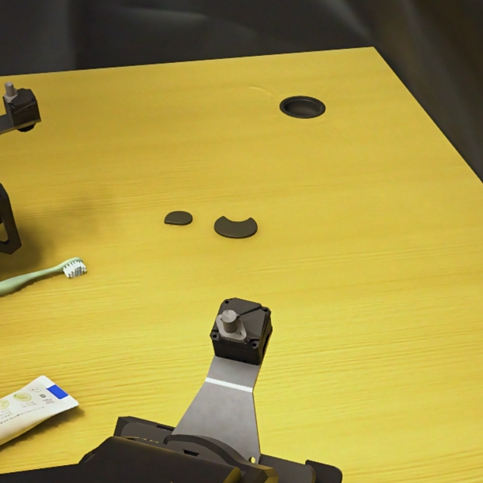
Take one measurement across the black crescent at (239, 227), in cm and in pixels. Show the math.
Actual size ≈ 4.5 cm
Edge pixels: (213, 226), (257, 229)
Apparent size = √((257 - 213)² + (229 - 226)²) = 44 px
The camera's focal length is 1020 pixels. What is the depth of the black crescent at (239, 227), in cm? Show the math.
Distance from the camera = focal length · actual size / apparent size = 1020 · 4.5 / 44 = 104.3 cm
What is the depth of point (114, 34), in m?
1.647
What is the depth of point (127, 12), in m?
1.639
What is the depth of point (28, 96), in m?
0.897
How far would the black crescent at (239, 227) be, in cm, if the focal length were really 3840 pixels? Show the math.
Distance from the camera = focal length · actual size / apparent size = 3840 · 4.5 / 44 = 392.7 cm
